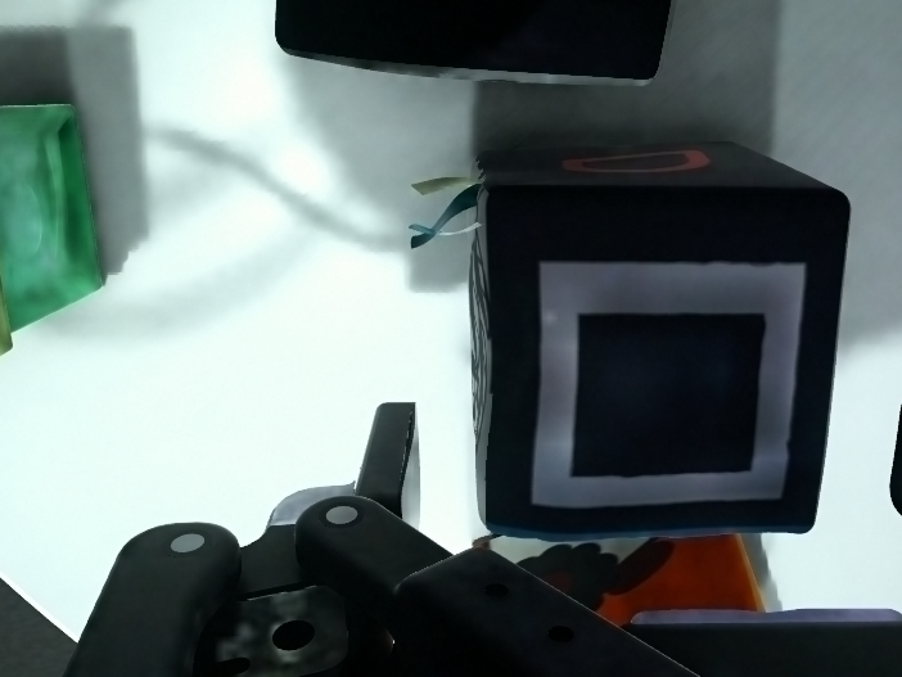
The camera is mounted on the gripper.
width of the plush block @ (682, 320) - 7.8 cm
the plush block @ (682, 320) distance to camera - 17.9 cm
